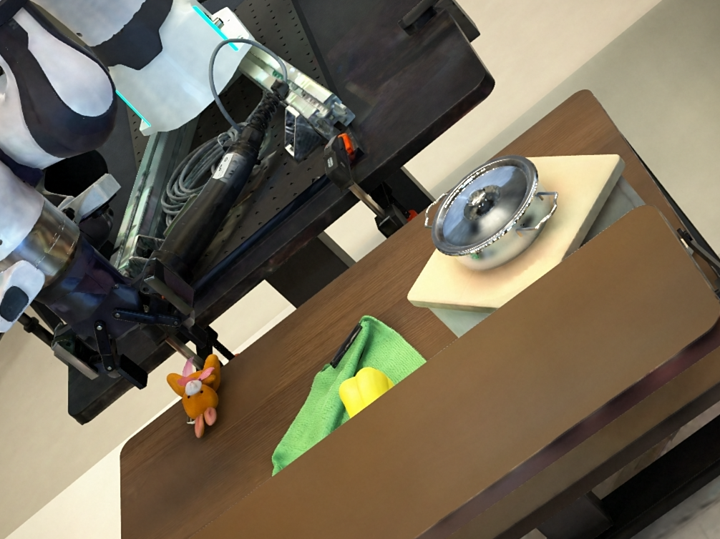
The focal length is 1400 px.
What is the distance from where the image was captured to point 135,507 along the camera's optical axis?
4.658 ft

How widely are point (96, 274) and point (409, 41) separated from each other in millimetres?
488

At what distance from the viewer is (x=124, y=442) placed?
3.084 metres

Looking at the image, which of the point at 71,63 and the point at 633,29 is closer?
the point at 71,63

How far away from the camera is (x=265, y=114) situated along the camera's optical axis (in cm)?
158.6

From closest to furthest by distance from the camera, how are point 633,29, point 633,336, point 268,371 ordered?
point 633,336, point 268,371, point 633,29

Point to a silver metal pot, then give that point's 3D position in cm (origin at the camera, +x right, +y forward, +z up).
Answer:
(505, 244), at (11.0, 105.2, 1.9)

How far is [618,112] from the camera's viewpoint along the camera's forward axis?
2.633 metres

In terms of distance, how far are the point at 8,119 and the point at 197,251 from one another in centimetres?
32.5

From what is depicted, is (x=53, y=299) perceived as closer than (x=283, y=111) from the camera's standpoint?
Yes

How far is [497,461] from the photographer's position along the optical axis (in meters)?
0.906

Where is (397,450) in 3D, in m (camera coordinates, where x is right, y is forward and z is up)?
(0.026, 0.980, -0.127)

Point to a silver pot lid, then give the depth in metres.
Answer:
(479, 211), 1.079 metres

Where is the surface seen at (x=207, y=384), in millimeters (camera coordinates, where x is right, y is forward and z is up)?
(-156, 1436, -118)

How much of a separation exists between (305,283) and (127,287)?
1.004 ft

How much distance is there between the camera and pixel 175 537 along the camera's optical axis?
1337 mm

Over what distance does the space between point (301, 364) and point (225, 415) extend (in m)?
0.101

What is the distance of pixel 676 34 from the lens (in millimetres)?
2672

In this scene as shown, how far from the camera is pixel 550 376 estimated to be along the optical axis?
92.5cm

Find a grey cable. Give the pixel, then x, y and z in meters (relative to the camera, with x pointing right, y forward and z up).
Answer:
(240, 41), at (-0.137, 1.607, 0.263)

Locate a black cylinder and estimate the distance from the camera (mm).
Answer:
(197,210), 1540 mm
